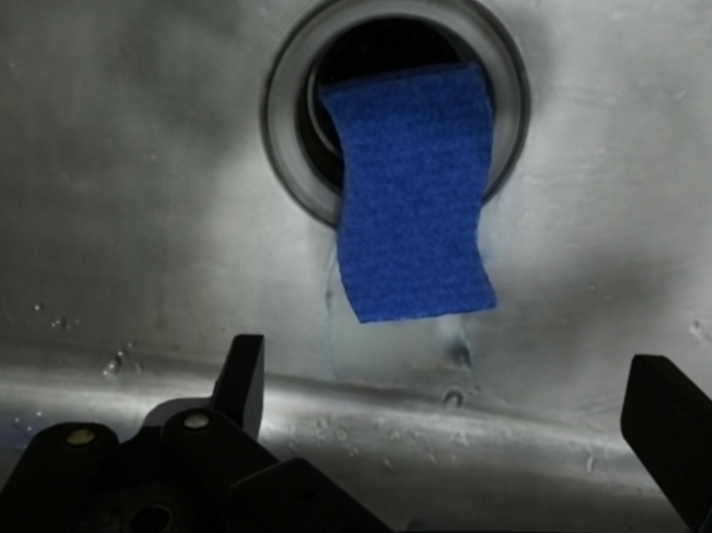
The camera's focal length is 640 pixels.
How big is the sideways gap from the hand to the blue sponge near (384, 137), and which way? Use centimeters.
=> 0.5cm to the left
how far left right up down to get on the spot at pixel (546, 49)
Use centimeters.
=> 6.3cm to the right; 7.8cm up
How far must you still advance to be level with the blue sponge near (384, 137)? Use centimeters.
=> 12.4cm
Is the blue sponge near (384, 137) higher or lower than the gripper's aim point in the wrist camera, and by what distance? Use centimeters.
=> 4.2cm up
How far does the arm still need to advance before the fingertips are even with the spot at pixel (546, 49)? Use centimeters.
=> 13.2cm
